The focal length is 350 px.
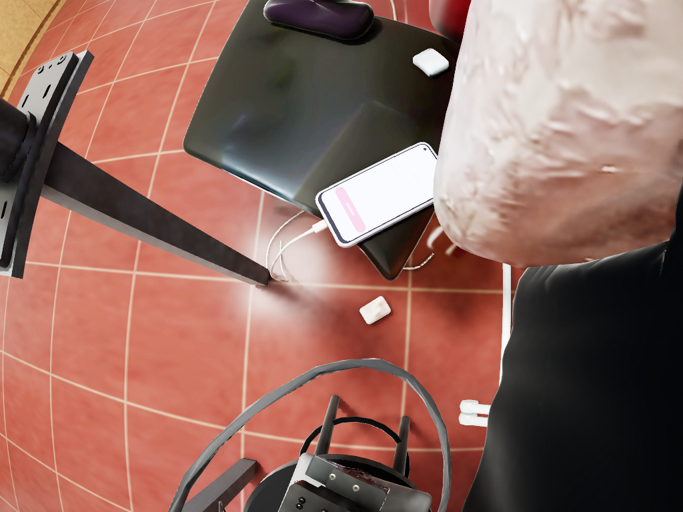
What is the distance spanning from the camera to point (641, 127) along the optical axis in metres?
0.12

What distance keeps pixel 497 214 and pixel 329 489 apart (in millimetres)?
277

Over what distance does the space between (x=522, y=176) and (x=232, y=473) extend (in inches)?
31.99

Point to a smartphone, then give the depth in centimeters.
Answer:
(371, 194), 41.1 centimeters

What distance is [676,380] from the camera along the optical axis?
0.09 m

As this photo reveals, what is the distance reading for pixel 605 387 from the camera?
14.9 centimetres

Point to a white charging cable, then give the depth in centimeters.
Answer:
(323, 223), 41.3 centimeters

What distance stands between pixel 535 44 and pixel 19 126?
354 millimetres

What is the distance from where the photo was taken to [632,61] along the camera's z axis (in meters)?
0.10

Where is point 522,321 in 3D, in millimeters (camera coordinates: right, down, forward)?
(176, 64, 304)

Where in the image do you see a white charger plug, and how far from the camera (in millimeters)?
(375, 312), 797 millimeters

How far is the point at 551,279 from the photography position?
0.24m

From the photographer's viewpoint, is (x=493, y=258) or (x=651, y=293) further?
(x=493, y=258)

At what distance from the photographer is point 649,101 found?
0.11 meters

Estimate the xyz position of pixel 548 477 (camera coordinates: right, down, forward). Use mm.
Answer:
(149, 159, 184)

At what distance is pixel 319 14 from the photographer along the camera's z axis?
45.8 centimetres

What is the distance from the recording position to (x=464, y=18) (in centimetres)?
34.4

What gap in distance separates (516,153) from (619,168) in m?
0.07

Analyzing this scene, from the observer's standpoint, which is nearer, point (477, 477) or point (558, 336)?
point (558, 336)

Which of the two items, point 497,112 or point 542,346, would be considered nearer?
point 497,112
